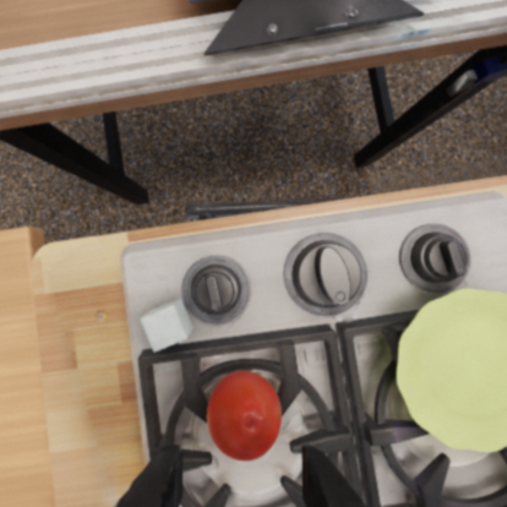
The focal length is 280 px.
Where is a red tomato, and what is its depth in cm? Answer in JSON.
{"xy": [243, 430], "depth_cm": 14.9}
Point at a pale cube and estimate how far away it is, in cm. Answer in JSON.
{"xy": [168, 319], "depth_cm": 17.8}
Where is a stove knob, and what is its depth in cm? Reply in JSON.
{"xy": [214, 300], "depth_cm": 18.0}
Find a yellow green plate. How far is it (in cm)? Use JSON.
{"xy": [458, 379], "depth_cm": 17.3}
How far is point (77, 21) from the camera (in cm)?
22.9
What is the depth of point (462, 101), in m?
0.428
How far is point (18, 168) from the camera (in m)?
0.764
